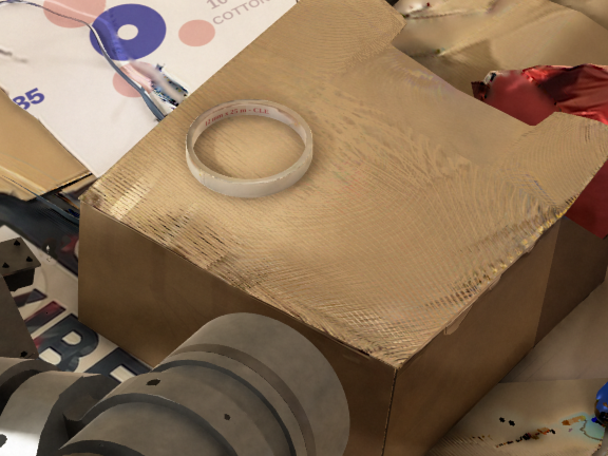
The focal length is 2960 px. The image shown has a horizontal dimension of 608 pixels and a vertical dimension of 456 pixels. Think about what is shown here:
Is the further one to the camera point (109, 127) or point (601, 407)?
point (109, 127)

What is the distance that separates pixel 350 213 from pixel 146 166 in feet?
0.47

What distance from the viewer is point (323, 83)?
2.03 meters

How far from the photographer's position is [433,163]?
197.5 cm

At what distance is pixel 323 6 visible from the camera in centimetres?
207.9

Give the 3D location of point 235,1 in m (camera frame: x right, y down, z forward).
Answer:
(-0.051, -0.170, 2.222)

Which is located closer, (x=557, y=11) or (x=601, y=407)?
(x=601, y=407)

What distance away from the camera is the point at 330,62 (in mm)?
2045

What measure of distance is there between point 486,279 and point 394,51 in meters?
0.24

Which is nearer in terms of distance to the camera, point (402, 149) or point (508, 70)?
point (402, 149)

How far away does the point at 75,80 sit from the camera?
2.18 metres

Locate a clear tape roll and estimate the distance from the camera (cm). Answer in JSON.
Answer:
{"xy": [272, 187], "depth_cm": 194.0}

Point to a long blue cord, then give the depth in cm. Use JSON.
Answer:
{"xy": [111, 62], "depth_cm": 218.5}

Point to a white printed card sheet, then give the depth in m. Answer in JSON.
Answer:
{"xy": [27, 38], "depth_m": 2.208}

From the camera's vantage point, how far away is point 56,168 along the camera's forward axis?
2.13 m

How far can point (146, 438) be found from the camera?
1.05 m

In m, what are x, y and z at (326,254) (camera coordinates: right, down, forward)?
(0.015, 0.017, 1.909)

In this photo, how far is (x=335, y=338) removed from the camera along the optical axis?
185.7cm

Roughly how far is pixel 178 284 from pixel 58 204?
0.691 ft

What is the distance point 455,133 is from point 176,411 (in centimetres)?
96.3
